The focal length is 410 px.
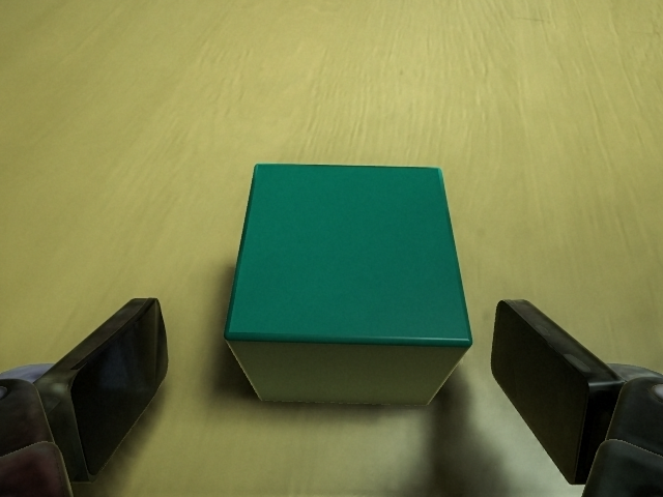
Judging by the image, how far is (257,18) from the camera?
25.1 cm

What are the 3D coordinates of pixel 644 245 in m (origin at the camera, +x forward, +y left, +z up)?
(0.154, -0.118, 0.001)

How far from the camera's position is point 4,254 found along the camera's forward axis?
0.504 feet

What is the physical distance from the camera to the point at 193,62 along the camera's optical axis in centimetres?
22.4

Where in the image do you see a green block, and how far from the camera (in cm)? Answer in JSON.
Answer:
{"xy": [362, 317], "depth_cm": 8.4}

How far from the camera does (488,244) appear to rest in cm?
15.5

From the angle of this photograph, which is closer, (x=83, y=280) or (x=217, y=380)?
(x=217, y=380)

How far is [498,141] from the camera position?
0.188 meters

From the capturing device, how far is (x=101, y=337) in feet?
0.271

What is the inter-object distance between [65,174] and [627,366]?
20.5 cm

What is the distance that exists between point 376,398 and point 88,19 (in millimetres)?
279

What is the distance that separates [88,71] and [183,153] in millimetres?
90

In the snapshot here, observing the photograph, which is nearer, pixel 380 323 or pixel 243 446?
pixel 380 323

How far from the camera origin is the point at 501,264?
150mm

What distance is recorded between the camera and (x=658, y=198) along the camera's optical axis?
0.168 meters

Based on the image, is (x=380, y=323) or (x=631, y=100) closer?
(x=380, y=323)

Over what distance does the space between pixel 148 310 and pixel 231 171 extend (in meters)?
0.095

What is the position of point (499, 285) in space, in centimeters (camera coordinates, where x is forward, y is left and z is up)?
(14.5, -6.0, -1.3)
